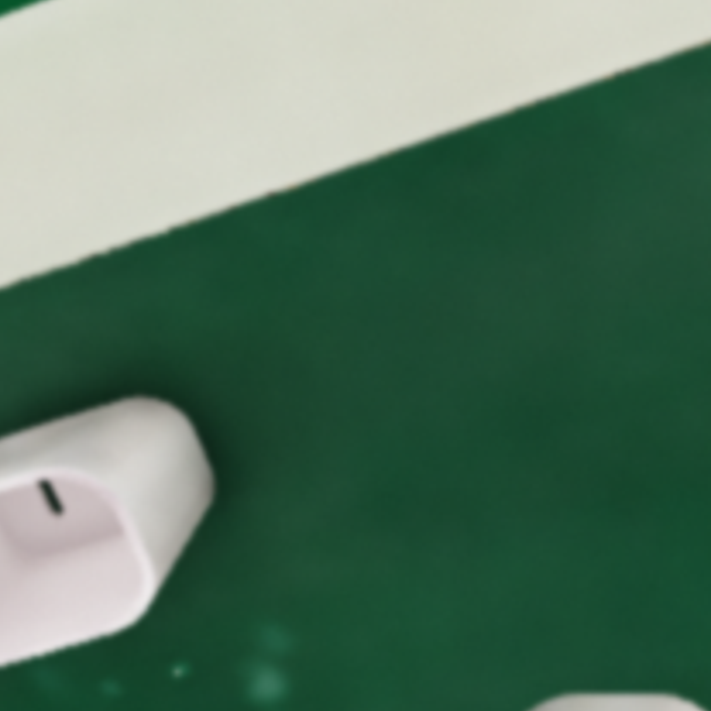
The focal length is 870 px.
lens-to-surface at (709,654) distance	174 mm.
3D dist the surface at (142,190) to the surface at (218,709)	109 mm.
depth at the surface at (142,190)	164 mm.
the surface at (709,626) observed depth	173 mm.
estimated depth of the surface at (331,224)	163 mm.
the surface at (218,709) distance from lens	186 mm.
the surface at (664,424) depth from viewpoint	165 mm.
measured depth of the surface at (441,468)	170 mm.
